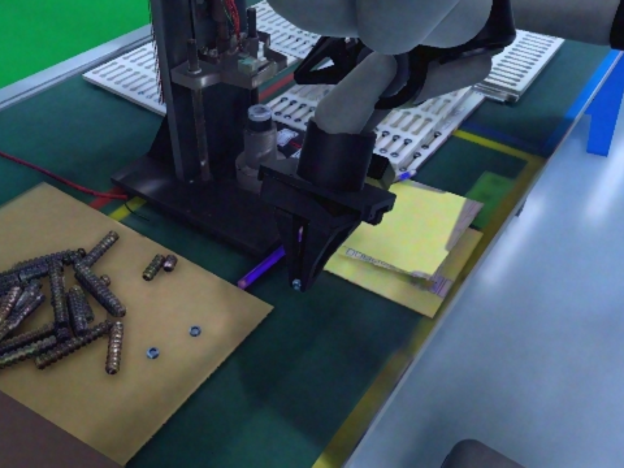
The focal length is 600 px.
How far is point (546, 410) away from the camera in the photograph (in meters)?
1.386

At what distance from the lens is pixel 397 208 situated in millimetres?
662

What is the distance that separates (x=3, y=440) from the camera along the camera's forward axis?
24.6cm

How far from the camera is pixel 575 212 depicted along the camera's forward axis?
1915 millimetres

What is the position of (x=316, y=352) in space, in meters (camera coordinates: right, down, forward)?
(0.004, 0.105, 0.530)

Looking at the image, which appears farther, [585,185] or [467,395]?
[585,185]

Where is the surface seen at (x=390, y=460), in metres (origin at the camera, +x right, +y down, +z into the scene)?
(0.167, 0.483, 1.282)

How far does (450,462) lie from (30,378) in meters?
0.811

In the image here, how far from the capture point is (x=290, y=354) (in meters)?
0.528

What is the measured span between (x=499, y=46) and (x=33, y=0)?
993 mm

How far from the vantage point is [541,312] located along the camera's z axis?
1603 millimetres

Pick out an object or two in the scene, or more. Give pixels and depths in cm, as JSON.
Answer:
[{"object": "black press", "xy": [206, 181], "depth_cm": 67.2}, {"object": "white tray", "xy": [469, 104], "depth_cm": 84.3}, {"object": "dark ribbed rod", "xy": [77, 345], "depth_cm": 51.5}]

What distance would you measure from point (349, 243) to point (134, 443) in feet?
0.927

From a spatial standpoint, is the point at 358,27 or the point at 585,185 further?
the point at 585,185

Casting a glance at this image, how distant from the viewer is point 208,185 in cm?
67.6

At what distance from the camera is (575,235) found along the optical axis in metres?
1.833

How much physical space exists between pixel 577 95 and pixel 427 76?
0.556 metres

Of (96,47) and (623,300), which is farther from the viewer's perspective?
(623,300)
